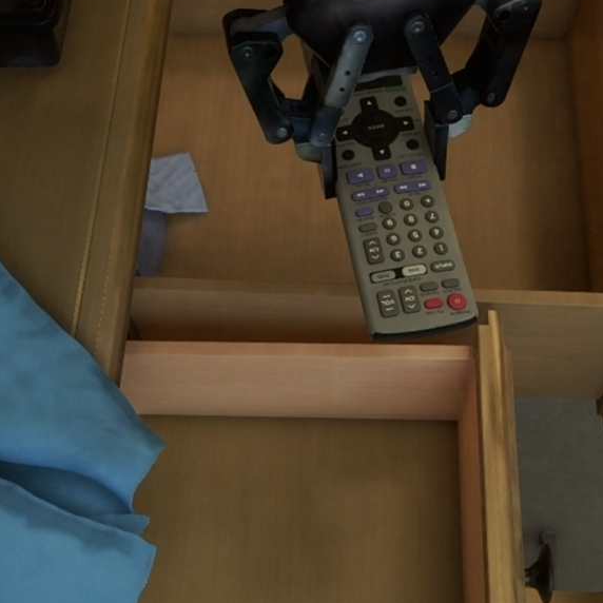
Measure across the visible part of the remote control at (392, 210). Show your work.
Actual size: about 5.2 cm
Edges: (343, 225), (444, 196)
Apparent size = sqrt((444 - 343)^2 + (225 - 196)^2) = 105 px
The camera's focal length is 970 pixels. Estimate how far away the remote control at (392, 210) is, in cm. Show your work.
Distance = focal length * actual size / apparent size = 970 * 5.2 / 105 = 48.0 cm
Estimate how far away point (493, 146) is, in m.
0.74
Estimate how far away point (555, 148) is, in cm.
73.8
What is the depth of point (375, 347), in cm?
52.8
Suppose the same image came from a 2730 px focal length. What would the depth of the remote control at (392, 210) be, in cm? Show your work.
Distance = focal length * actual size / apparent size = 2730 * 5.2 / 105 = 135.2 cm
